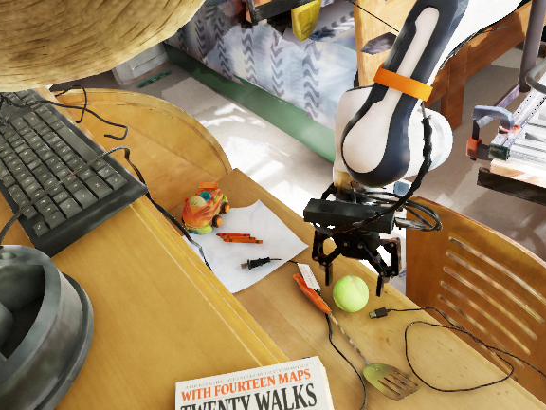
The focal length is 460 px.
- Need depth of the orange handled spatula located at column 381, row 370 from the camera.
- 741 mm
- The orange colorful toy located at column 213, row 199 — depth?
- 1055 mm
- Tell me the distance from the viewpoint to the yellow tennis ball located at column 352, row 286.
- 801 mm
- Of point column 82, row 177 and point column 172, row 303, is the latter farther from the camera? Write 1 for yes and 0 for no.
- 0
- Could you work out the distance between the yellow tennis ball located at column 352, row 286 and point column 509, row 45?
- 1903 mm
